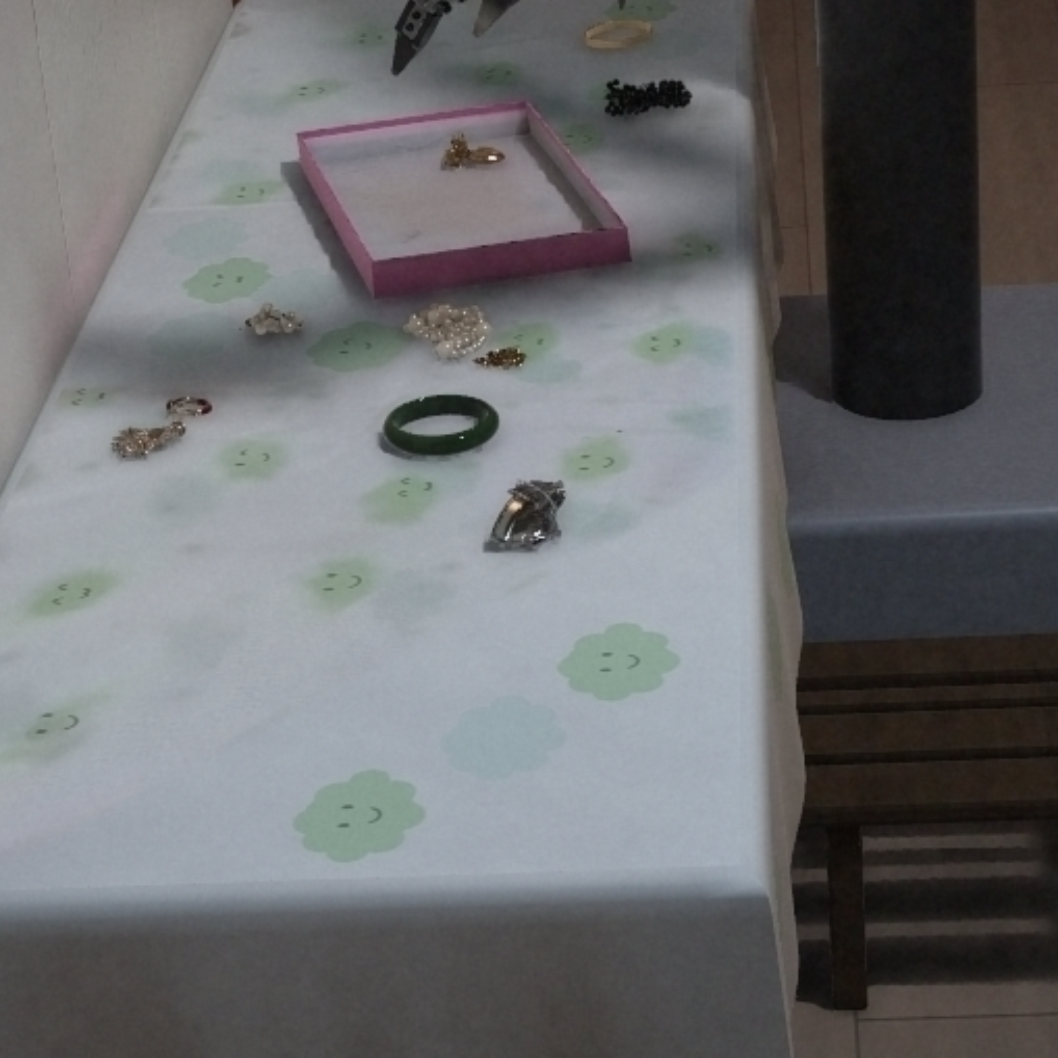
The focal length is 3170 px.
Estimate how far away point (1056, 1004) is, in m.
2.339
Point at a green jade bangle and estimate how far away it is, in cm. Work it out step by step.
Position in the image: (429, 404)
Edge pixels: (382, 426), (498, 426)
Apparent size = 498 - 382 = 116 px
Real size ≈ 7.6 cm
Depth = focal length × real size / apparent size = 3170 × 7.6 / 116 = 207.7 cm
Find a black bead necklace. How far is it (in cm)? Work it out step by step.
Position in the image: (666, 88)
Edge pixels: (606, 97), (689, 97)
Apparent size = 689 - 606 = 83 px
Real size ≈ 7.1 cm
Depth = focal length × real size / apparent size = 3170 × 7.1 / 83 = 271.2 cm
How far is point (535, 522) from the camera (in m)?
1.924
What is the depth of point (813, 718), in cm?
238.0
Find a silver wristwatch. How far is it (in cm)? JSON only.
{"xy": [531, 529], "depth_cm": 191.7}
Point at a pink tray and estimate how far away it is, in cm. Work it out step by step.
Position in the image: (431, 237)
Edge pixels: (328, 216), (589, 179)
Apparent size = √((589 - 328)² + (216 - 179)²) = 264 px
Real size ≈ 20.2 cm
Depth = focal length × real size / apparent size = 3170 × 20.2 / 264 = 242.6 cm
